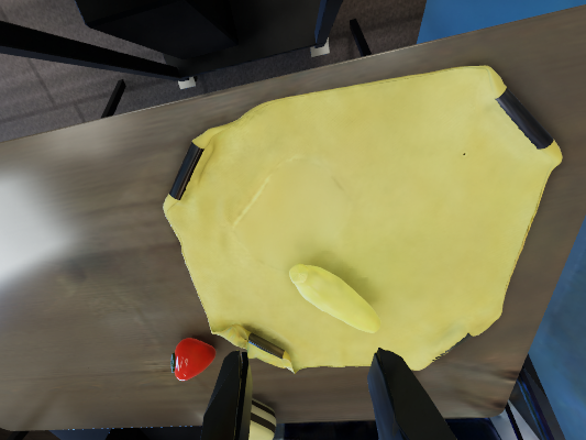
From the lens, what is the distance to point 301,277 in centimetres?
18.5

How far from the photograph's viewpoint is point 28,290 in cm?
24.9

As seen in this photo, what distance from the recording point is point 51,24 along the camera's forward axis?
734 mm

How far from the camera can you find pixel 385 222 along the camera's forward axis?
0.645 feet

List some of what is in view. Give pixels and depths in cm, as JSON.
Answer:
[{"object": "red toy strawberry", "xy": [187, 365], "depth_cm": 24.1}, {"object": "yellow toy banana", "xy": [341, 303], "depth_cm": 19.6}]

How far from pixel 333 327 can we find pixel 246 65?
84.0cm

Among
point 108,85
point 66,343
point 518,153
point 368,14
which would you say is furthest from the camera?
point 108,85

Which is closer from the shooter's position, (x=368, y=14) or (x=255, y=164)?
(x=255, y=164)

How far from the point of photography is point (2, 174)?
18.8 cm

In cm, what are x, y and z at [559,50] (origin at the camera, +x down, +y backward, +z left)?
(-10.0, -14.2, -15.7)

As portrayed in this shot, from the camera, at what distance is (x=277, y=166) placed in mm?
177

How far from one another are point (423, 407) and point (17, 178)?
313 mm

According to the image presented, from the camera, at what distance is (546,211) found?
18.9 cm

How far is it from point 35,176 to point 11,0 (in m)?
1.07

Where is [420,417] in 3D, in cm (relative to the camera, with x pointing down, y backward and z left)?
(6.6, -7.9, -4.2)

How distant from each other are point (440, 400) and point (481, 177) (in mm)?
309

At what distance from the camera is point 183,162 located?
17.1cm

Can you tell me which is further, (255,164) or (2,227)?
(2,227)
